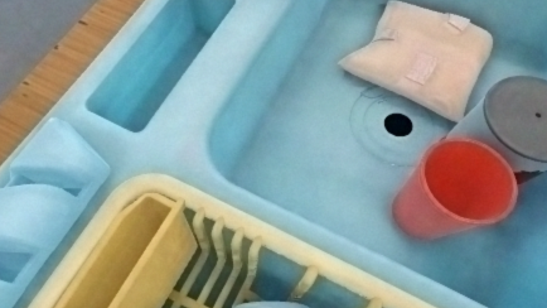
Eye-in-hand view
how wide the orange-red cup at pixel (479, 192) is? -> Looks like 1.6 inches.
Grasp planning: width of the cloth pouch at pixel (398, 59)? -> About 2.8 inches across.
